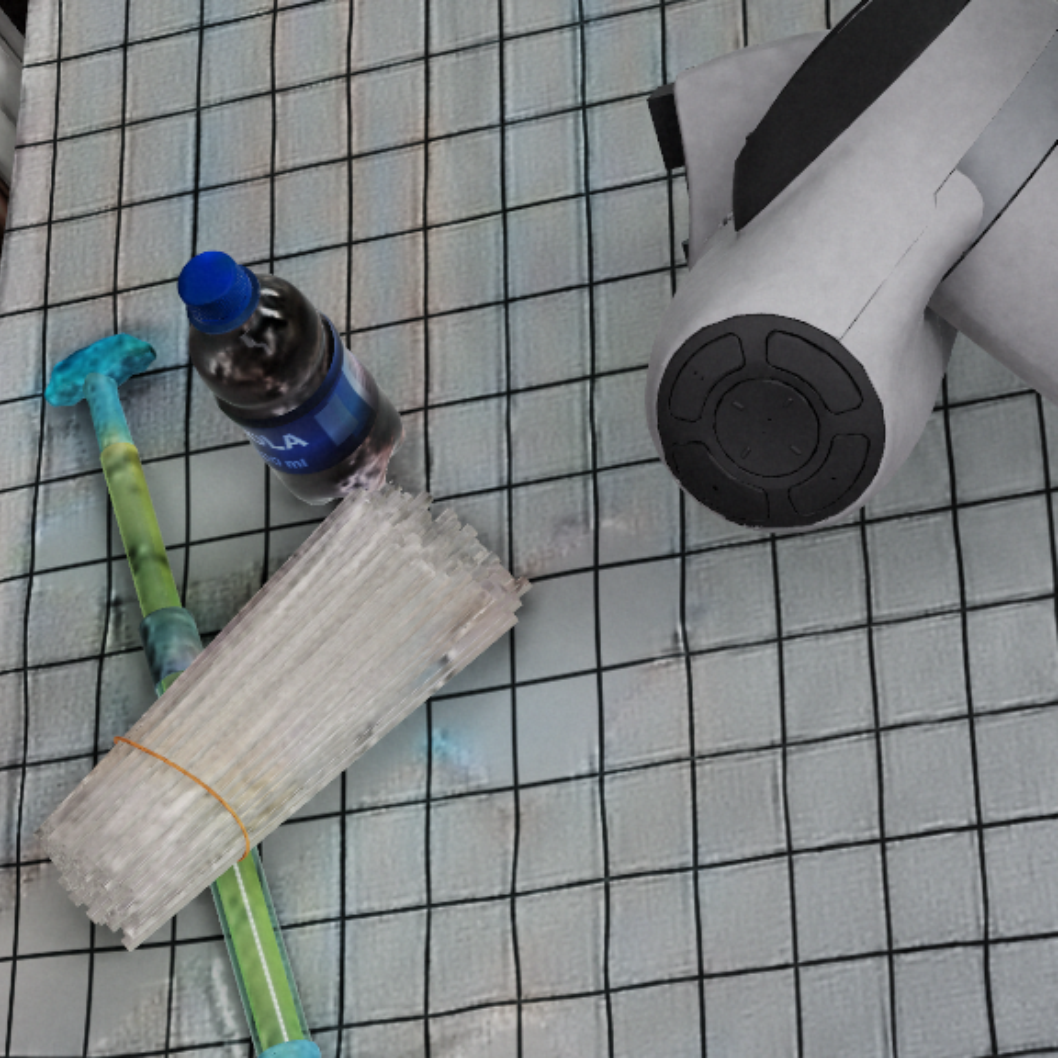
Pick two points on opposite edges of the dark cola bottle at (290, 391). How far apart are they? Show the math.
Actual span: about 5.5 cm
Opposite edges: (243, 429), (347, 347)
Apparent span = sqrt((347 - 243)^2 + (429 - 347)^2) = 132 px
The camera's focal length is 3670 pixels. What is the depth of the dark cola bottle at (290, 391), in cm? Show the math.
Depth = focal length * actual span / apparent span = 3670 * 5.5 / 132 = 152.9 cm
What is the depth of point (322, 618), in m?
1.485
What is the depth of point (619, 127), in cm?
161.4
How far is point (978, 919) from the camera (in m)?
1.382
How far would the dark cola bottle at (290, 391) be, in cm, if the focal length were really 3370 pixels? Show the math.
Depth = focal length * actual span / apparent span = 3370 * 5.5 / 132 = 140.4 cm
